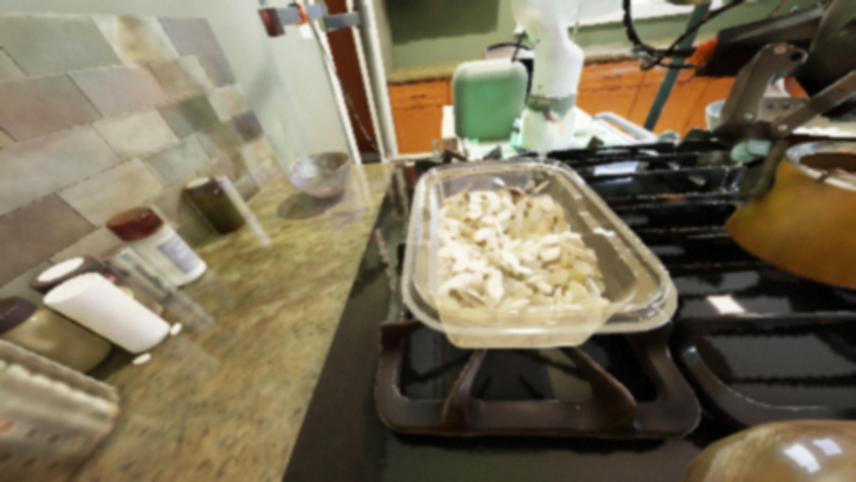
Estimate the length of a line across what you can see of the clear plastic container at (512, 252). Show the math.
Physical size ≈ 14.1 cm
Edges: (404, 252), (651, 252)
Size in pixels = 651 − 404 = 247 px
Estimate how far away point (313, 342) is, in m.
0.264
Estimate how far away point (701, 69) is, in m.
0.265
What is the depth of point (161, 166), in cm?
37.3
